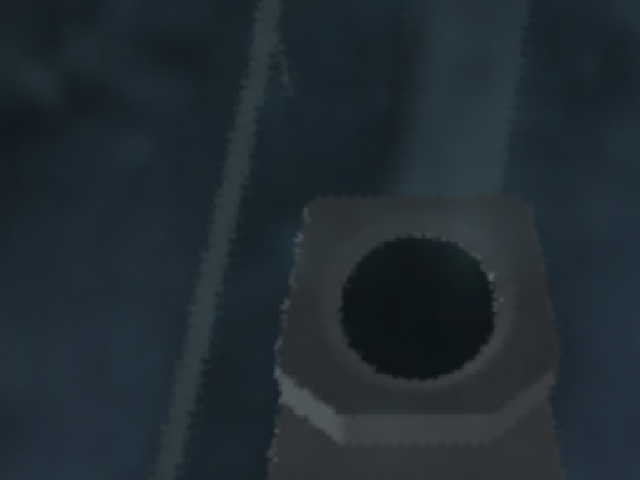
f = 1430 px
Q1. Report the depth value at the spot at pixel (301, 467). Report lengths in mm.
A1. 77 mm

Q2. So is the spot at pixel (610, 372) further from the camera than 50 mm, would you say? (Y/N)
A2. Y

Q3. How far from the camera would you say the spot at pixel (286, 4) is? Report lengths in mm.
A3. 85 mm

